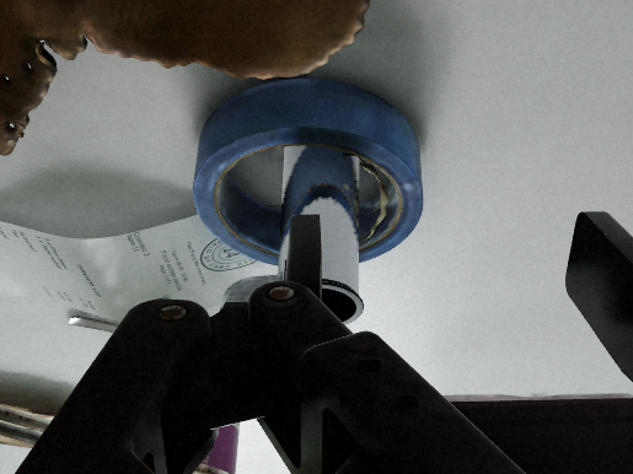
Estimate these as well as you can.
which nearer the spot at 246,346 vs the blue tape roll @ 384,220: The spot at 246,346.
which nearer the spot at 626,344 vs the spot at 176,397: The spot at 176,397.
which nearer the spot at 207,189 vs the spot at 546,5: The spot at 546,5.
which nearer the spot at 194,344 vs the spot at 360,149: The spot at 194,344.
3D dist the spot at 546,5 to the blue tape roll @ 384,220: 0.110 meters.
